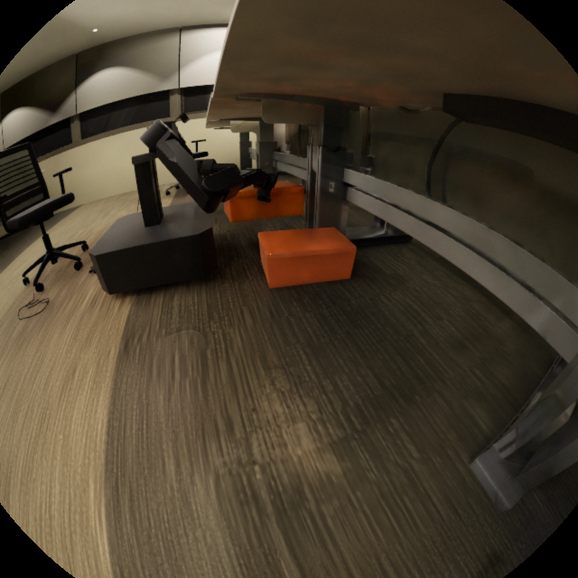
| further back: the orange box seen at (x=324, y=267) or point (x=493, y=368) | the orange box seen at (x=324, y=267) |
| the chair seen at (x=25, y=195) depth value | 97 cm |
| estimated 3D distance, the chair seen at (x=25, y=195) to the orange box seen at (x=324, y=267) | 217 cm |
| depth to point (x=369, y=234) | 150 cm |
| Euclidean point (x=369, y=234)–point (x=493, y=368) | 108 cm |
| camera depth of point (x=382, y=125) | 104 cm |
| Euclidean point (x=194, y=420)–point (x=206, y=308) | 49 cm |
